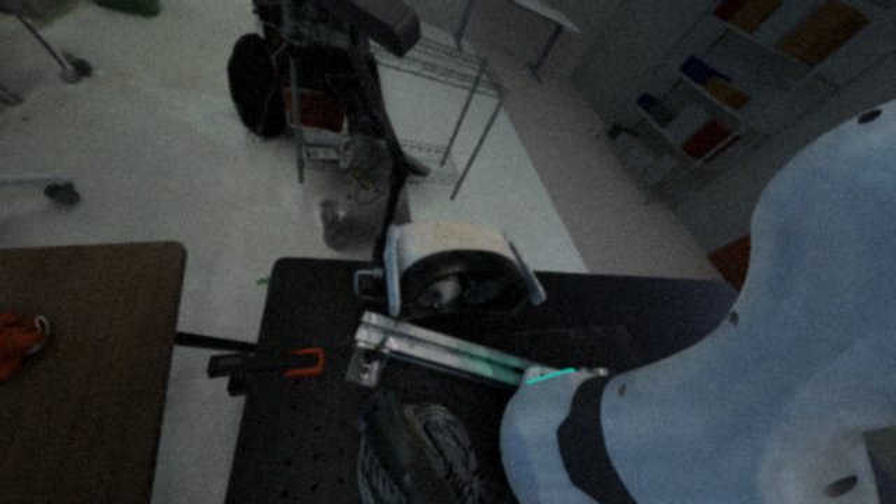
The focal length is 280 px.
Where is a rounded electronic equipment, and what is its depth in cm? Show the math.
Pixel: (461, 279)
Edge pixels: (459, 221), (468, 312)
Size in the image = sqrt((468 - 459)**2 + (312 - 221)**2) = 91 px
Actual size ~ 12.6 cm
Distance from the camera = focal length * actual size / size in the image = 280 * 12.6 / 91 = 38.8 cm
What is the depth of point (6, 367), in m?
0.288
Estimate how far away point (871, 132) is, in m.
0.110
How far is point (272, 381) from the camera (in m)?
0.321
